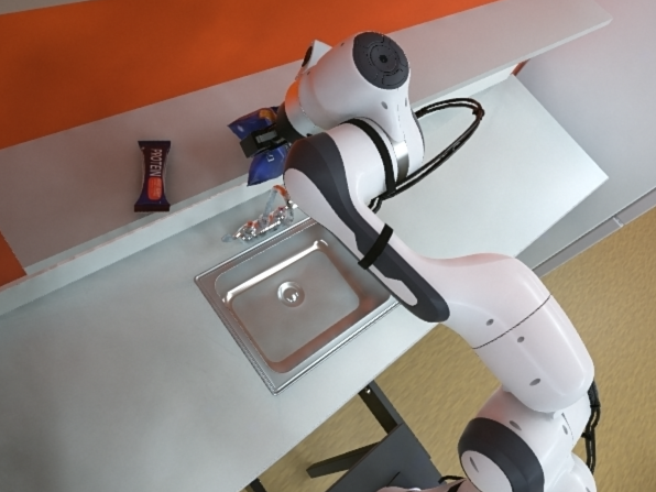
<question>does the purple snack bar at (152, 195) sit further than 0.5 meters away from the lens
A) No
B) Yes</question>
<answer>B</answer>
<question>does the spot at (263, 197) sit further than 2 meters away from the lens
A) Yes
B) No</question>
<answer>B</answer>
<question>does the spot at (454, 193) sit further than 1 meter away from the lens
A) Yes
B) No</question>
<answer>A</answer>
<question>does the spot at (460, 37) sit further than 2 meters away from the lens
A) No
B) Yes</question>
<answer>A</answer>
